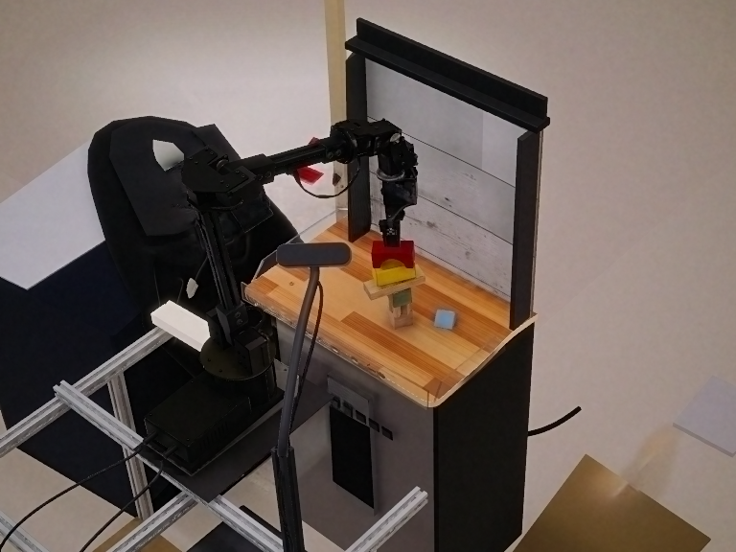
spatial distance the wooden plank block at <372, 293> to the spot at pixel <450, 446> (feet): 0.9
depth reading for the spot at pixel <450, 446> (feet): 6.7
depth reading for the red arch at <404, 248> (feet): 6.4
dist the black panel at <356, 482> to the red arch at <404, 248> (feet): 1.5
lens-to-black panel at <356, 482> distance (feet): 7.3
